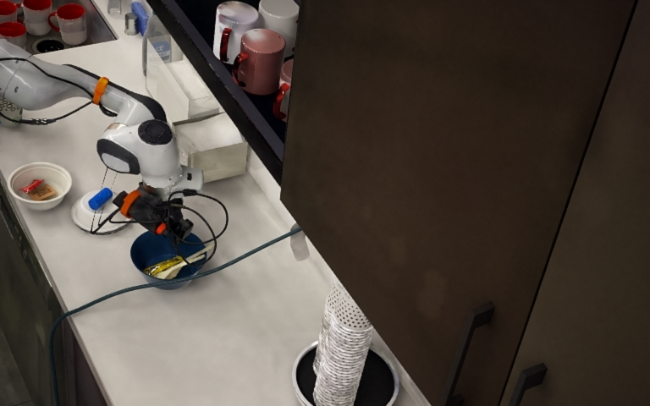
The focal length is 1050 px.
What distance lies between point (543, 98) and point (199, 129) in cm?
172.0

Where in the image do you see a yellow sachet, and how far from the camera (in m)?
(154, 271), 2.461 m

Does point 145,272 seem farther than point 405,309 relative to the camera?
Yes

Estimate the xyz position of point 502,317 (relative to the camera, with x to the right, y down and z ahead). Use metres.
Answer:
(0.219, 0.142, 1.302)

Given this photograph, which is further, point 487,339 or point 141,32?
point 141,32

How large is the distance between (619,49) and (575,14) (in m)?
0.066

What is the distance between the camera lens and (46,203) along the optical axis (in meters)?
2.551

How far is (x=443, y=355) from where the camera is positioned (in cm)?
145.2

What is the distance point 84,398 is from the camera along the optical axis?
2.585m

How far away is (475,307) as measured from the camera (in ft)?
4.433

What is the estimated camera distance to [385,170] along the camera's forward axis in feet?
4.813

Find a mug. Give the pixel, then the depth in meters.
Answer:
[252,78], 1.922 meters

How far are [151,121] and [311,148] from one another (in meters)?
0.649

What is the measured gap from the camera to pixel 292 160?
5.671ft

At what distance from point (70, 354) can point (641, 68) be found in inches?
74.06

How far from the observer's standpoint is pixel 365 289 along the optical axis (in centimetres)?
161.3

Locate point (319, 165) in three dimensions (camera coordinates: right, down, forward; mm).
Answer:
(-9, -59, 1645)

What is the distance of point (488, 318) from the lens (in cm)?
132.0

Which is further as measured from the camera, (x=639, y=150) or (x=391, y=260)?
(x=391, y=260)
